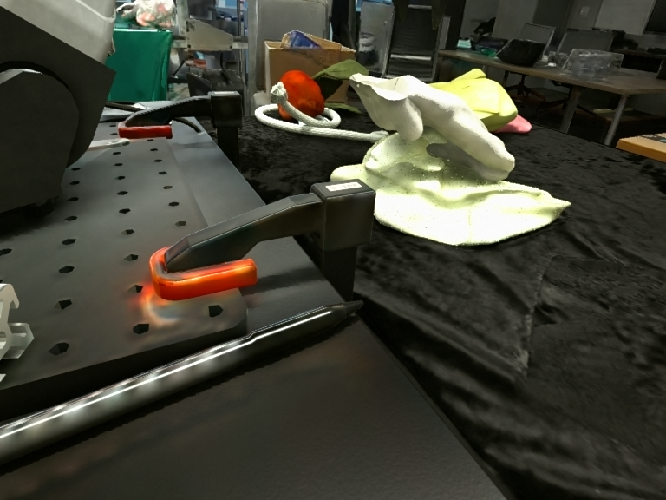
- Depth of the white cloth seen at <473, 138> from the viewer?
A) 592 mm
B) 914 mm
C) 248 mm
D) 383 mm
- D
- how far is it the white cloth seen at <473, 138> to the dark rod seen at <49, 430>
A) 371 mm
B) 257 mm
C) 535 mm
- A
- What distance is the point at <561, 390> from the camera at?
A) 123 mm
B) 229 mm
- B
